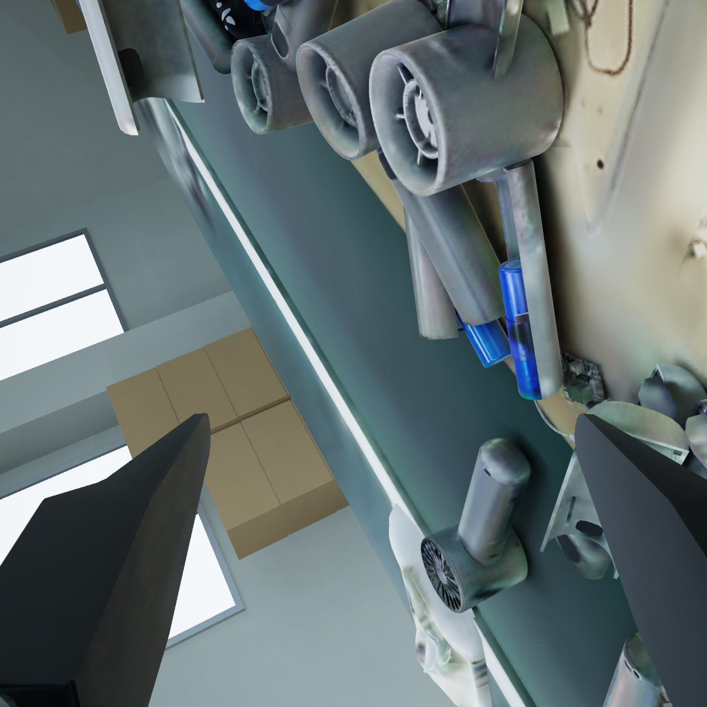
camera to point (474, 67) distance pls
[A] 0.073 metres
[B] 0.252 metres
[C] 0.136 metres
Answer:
B
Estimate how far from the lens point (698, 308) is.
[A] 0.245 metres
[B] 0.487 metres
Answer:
A
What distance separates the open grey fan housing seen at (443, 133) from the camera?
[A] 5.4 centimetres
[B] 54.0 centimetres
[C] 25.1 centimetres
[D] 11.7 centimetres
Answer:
C
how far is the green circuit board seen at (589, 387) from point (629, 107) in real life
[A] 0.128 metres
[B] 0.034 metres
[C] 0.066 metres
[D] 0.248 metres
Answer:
A
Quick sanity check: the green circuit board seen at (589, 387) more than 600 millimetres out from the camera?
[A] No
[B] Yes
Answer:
A
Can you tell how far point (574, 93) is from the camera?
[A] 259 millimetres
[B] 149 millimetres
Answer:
A
